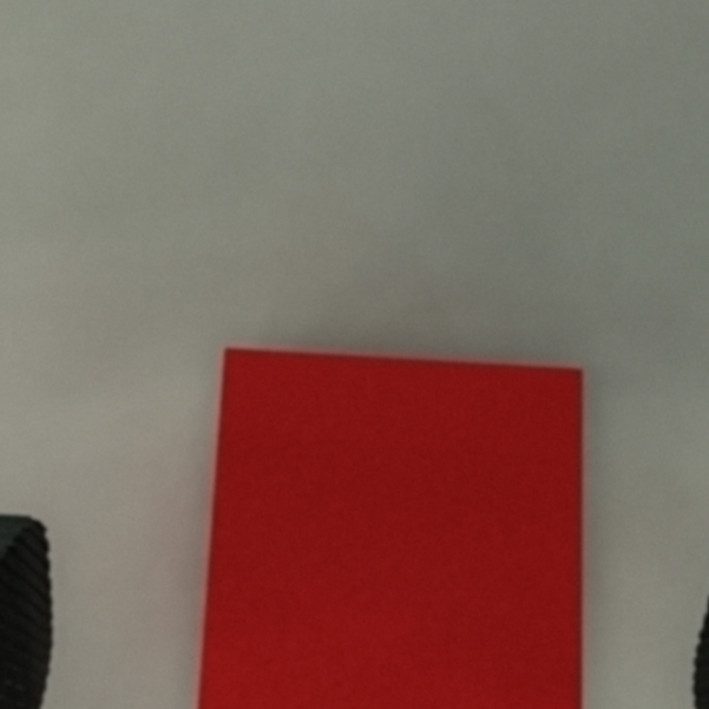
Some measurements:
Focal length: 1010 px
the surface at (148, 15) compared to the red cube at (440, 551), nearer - the red cube at (440, 551)
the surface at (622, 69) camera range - 8.1 inches
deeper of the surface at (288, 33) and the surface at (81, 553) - the surface at (288, 33)
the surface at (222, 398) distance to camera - 5.3 inches
